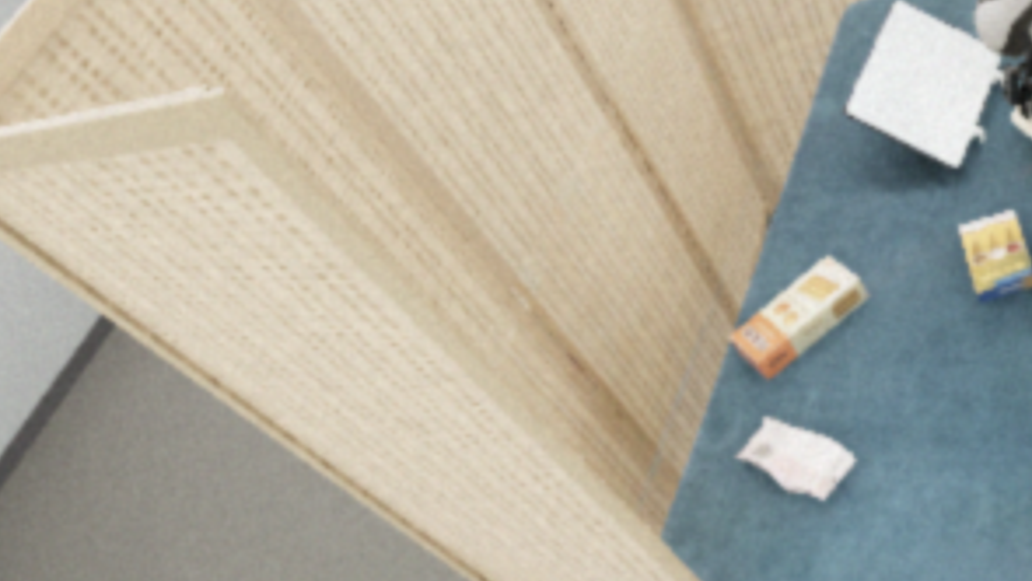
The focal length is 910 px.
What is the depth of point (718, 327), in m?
2.386
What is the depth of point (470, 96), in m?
1.589
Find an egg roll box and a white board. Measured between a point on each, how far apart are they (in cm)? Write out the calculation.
Egg roll box: pixel (753, 337), depth ≈ 153.7 cm
White board: pixel (935, 85), depth ≈ 162.7 cm
Difference across the image ≈ 56.8 cm
Depth difference = 162.7 - 153.7 = 9.0 cm
Total distance = √(difference across the image² + depth difference²) = √(56.8² + 9.0²) = 57.5 cm
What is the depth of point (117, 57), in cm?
107.7
